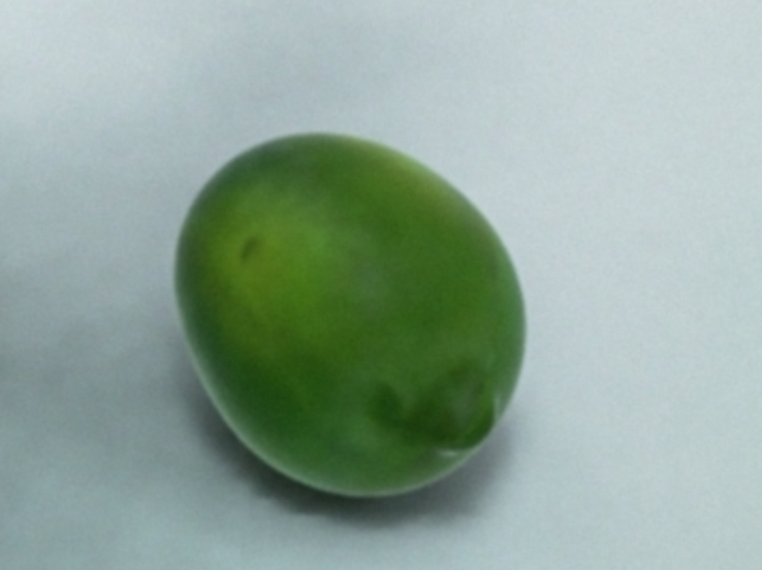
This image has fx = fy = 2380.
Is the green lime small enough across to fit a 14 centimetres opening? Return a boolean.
true
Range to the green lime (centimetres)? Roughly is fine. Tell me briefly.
In camera coordinates, the green lime has a depth of 43 centimetres.
